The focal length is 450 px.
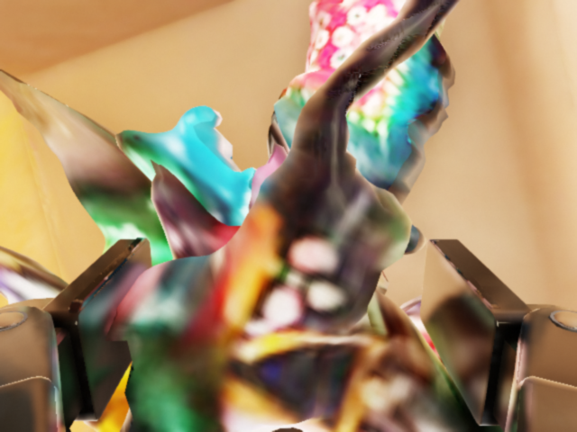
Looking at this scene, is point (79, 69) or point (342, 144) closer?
point (342, 144)

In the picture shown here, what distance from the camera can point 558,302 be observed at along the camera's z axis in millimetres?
155

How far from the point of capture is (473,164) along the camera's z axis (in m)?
0.157

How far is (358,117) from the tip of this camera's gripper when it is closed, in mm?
51

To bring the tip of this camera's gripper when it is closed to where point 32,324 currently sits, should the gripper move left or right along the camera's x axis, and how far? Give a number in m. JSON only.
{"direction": "left", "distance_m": 0.035}

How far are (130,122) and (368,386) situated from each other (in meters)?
0.147

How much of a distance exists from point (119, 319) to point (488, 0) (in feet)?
0.493

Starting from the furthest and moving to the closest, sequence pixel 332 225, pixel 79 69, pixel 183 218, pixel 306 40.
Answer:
pixel 79 69 > pixel 306 40 > pixel 183 218 > pixel 332 225

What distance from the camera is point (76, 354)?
0.072 metres

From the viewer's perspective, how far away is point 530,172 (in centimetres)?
15.3

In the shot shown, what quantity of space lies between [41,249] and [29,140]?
0.165ft

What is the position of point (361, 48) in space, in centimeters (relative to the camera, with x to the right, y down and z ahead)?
(1.4, -3.3, 8.8)

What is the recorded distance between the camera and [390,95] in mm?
134

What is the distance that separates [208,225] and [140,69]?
0.269 feet

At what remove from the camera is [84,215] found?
20.2 centimetres

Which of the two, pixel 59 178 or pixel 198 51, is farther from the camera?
pixel 59 178

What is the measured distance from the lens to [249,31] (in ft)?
0.568

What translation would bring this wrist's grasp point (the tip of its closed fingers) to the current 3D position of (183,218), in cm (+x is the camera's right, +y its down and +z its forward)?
(-3.4, -1.3, 3.0)

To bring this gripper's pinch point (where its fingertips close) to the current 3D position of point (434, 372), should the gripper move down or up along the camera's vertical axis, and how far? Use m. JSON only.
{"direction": "down", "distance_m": 0.020}

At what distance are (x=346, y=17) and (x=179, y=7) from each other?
0.070 m

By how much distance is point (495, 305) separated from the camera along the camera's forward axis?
0.074m

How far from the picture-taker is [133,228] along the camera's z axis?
0.178 m

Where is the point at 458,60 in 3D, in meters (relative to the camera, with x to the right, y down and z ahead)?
(0.059, -0.054, 0.155)

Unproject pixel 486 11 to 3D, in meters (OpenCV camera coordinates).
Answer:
(0.067, -0.069, 0.151)

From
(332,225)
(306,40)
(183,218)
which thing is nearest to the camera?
(332,225)

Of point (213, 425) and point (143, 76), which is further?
point (143, 76)

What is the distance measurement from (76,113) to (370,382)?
12.7cm
